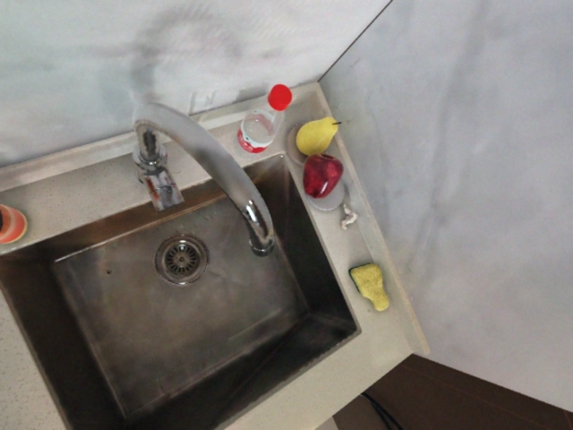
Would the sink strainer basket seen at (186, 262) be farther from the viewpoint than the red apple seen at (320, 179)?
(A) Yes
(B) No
A
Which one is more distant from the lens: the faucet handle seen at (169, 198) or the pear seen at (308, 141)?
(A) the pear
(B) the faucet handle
A
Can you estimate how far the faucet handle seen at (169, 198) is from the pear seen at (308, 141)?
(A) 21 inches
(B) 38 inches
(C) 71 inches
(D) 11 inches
D
